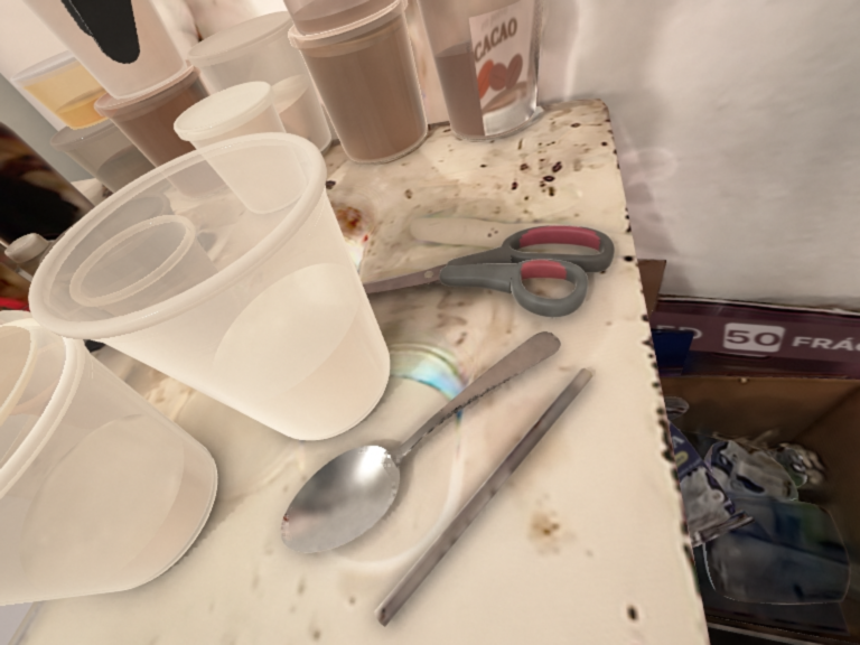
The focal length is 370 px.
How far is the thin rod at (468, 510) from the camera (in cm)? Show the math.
Real size ≈ 14.8 cm
Opposite edges: (378, 620), (587, 369)
Size in pixels = √((587 - 378)² + (620 - 369)²) = 327 px
Depth = focal length × real size / size in pixels = 370 × 14.8 / 327 = 16.7 cm
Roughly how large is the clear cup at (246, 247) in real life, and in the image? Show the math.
Real size ≈ 10.9 cm
Opposite edges: (186, 385), (296, 135)
Size in pixels = √((296 - 186)² + (385 - 135)²) = 273 px
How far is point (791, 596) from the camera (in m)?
0.54
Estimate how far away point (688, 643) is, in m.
0.13
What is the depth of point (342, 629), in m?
0.16
